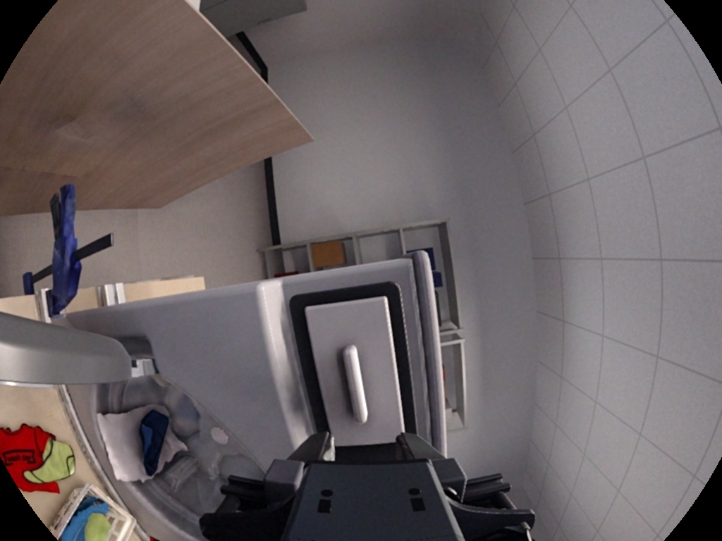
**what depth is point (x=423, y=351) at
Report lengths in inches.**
about 6.7 in

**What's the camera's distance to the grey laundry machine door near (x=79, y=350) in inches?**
about 2.7 in

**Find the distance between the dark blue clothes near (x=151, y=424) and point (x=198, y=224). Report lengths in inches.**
about 66.3 in

